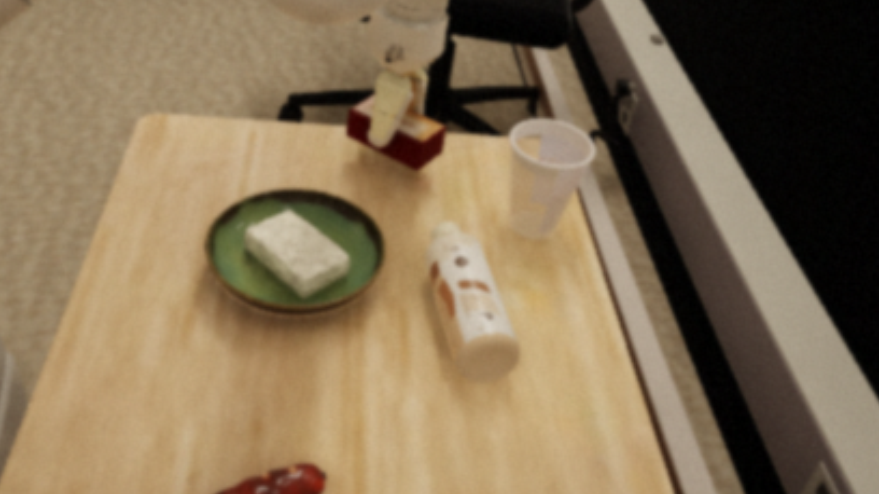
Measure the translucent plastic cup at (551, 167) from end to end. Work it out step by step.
True span ≈ 14.1 cm
Endpoints: (551, 121), (551, 234)
Apparent span = 234 - 121 = 113 px
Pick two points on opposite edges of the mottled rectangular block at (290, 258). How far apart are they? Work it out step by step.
True span ≈ 7.2 cm
Endpoints: (275, 275), (316, 229)
Apparent span = sqrt((316 - 275)^2 + (275 - 229)^2) = 62 px
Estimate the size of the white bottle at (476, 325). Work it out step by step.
True span ≈ 17.5 cm
Endpoints: (446, 233), (495, 379)
Apparent span = sqrt((495 - 446)^2 + (379 - 233)^2) = 154 px
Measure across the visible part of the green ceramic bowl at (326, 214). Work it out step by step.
True span ≈ 20.0 cm
Endpoints: (205, 252), (385, 252)
Apparent span = 385 - 205 = 180 px
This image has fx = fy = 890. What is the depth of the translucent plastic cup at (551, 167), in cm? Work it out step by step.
Distance = focal length * true span / apparent span = 890 * 14.1 / 113 = 111.1 cm
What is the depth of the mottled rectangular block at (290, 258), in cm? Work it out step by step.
Distance = focal length * true span / apparent span = 890 * 7.2 / 62 = 103.4 cm
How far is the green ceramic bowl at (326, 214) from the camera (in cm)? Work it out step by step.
Distance = focal length * true span / apparent span = 890 * 20.0 / 180 = 98.9 cm
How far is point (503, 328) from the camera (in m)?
0.891
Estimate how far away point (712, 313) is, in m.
1.571
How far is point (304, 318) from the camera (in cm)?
96.4
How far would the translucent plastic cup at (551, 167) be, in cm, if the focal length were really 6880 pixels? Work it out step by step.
Distance = focal length * true span / apparent span = 6880 * 14.1 / 113 = 858.5 cm
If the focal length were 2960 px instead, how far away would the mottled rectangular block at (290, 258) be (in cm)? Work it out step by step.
Distance = focal length * true span / apparent span = 2960 * 7.2 / 62 = 343.7 cm
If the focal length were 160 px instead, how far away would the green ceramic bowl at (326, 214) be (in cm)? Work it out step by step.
Distance = focal length * true span / apparent span = 160 * 20.0 / 180 = 17.8 cm
